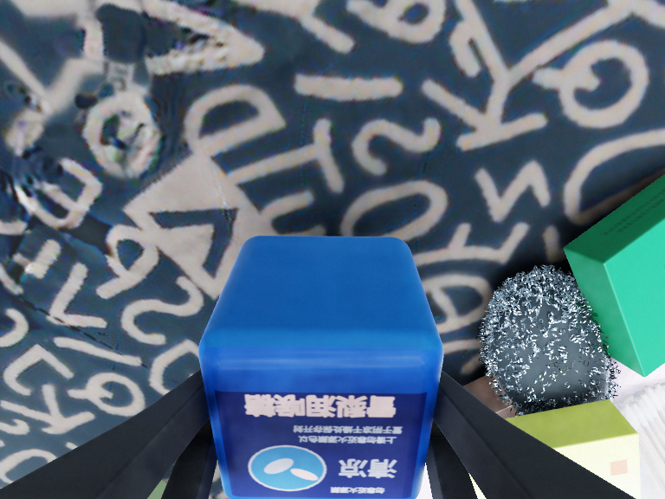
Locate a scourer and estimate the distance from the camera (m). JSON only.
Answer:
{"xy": [564, 353], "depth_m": 0.163}

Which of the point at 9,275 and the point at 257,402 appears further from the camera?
the point at 9,275

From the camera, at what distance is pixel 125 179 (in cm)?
15.9

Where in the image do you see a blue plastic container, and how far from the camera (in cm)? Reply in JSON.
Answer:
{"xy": [292, 346], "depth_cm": 8.5}

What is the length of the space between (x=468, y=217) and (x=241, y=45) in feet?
0.34

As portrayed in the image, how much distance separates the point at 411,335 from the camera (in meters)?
0.09

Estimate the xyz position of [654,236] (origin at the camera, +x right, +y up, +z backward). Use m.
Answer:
(0.105, 0.004, -0.137)

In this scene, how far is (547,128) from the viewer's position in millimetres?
151

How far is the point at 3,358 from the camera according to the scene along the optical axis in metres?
0.20

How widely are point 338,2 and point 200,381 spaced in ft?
0.39

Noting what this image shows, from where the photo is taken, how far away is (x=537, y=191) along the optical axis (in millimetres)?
162

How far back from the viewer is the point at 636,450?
0.15 metres

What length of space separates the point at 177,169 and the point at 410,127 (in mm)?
88

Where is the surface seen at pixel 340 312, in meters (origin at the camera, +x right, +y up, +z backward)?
(0.002, -0.014, -0.092)

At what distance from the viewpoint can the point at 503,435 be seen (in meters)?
0.07

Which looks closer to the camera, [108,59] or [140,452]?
[140,452]

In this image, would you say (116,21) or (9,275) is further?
(9,275)

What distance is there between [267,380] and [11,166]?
14.0 centimetres

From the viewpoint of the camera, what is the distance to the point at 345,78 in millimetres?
142
